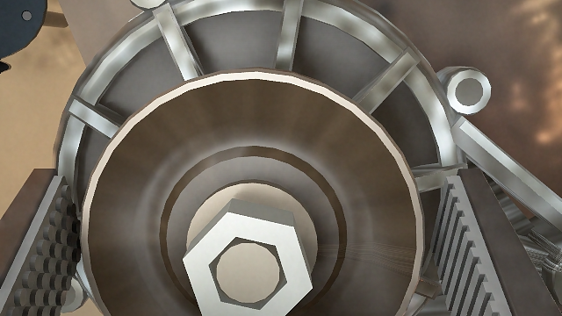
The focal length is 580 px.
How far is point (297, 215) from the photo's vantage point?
124mm

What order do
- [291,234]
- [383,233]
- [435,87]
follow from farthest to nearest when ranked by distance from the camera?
[435,87]
[383,233]
[291,234]

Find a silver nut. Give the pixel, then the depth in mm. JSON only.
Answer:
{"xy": [202, 279], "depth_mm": 110}

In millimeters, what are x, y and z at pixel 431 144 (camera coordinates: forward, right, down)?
(166, 43, -4)

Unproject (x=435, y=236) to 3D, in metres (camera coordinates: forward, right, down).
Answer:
(0.135, 0.036, 0.018)

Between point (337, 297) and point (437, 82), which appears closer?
point (337, 297)

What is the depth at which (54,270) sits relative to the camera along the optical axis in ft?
0.399

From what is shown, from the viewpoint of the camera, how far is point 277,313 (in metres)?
0.111

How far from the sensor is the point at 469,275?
11.1 centimetres

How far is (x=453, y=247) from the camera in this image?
4.76 inches

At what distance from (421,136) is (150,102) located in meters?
0.081

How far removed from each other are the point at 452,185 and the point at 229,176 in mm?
48

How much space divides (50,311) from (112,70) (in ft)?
0.219

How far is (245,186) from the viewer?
0.122 m

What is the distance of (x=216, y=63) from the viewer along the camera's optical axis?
16.2 cm

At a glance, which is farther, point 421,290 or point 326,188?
point 421,290

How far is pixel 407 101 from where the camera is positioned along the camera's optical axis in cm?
16.4

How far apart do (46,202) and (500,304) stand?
0.089 meters
